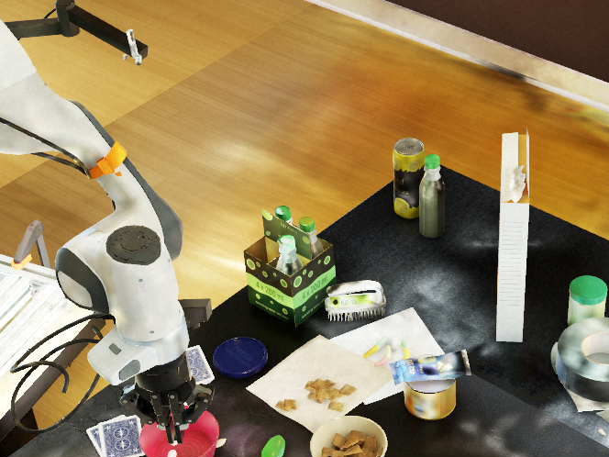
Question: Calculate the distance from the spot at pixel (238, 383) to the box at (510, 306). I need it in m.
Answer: approximately 0.46 m

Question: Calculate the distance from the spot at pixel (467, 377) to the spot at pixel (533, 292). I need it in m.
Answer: approximately 0.24 m

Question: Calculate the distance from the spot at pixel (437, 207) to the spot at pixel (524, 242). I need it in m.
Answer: approximately 0.34 m

